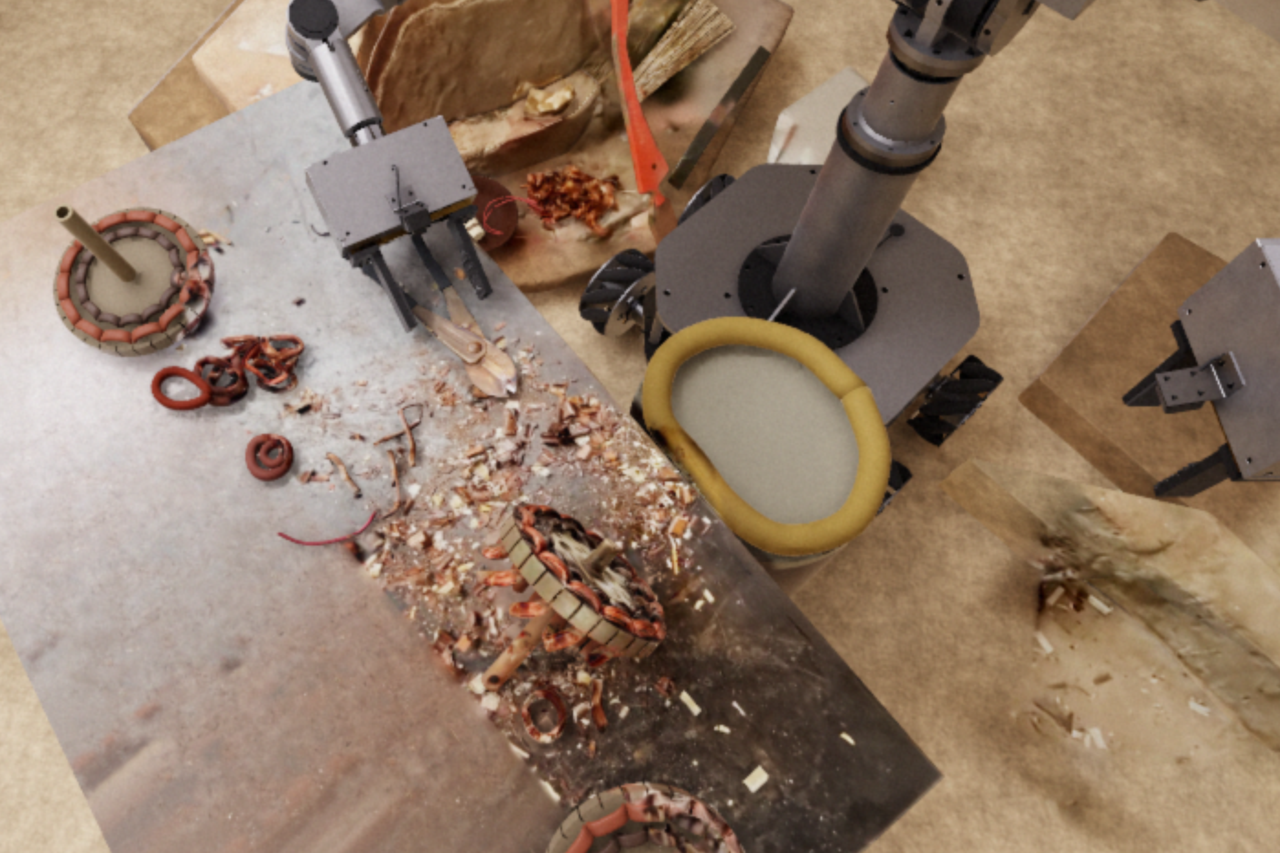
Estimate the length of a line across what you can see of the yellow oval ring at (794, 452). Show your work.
Physical size ~ 35.9 cm
Edge pixels: (685, 327), (864, 532)
Apparent size = sqrt((864 - 685)**2 + (532 - 327)**2) = 272 px
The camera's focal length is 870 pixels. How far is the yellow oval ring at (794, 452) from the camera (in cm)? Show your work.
Distance from the camera = focal length * physical size / apparent size = 870 * 35.9 / 272 = 114.8 cm
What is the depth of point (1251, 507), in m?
1.654
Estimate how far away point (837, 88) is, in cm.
208.7
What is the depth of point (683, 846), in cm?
60.7
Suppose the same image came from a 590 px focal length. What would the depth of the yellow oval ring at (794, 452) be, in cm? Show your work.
Distance from the camera = focal length * physical size / apparent size = 590 * 35.9 / 272 = 77.9 cm
